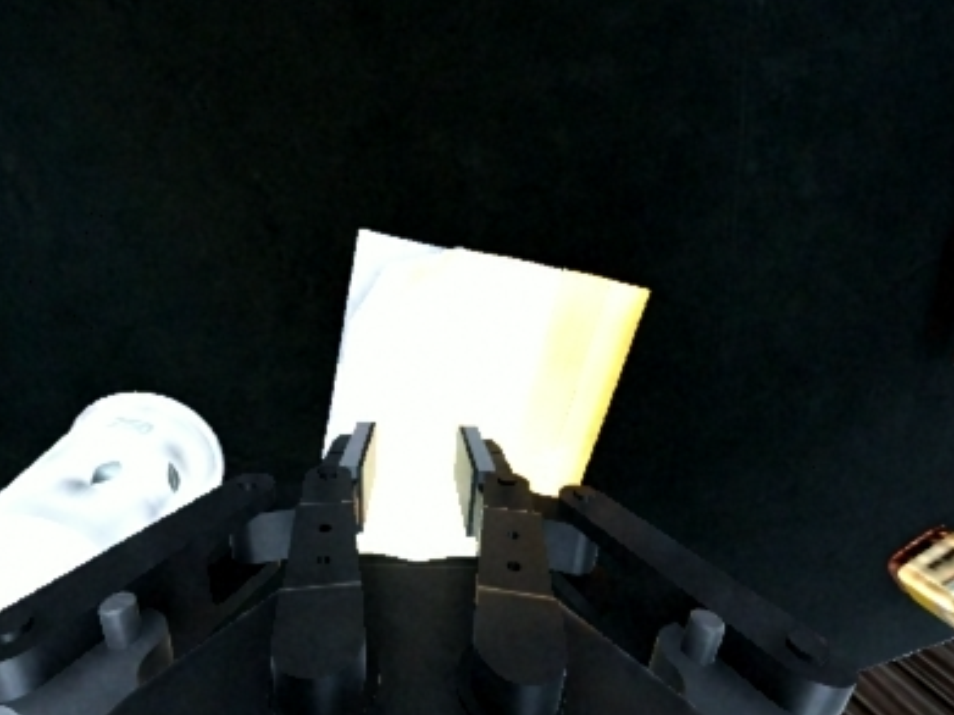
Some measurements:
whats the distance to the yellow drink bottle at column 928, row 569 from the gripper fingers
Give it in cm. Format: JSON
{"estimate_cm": 41.0}
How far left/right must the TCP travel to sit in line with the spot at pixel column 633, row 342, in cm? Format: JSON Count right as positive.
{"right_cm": 12.1}
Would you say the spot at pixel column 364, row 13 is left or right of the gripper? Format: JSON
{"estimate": "left"}
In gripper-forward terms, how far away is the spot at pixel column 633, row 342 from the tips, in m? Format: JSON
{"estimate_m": 0.101}
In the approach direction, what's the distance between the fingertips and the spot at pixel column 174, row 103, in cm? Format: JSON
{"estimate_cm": 7.3}
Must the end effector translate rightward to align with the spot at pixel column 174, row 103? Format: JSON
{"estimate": false}
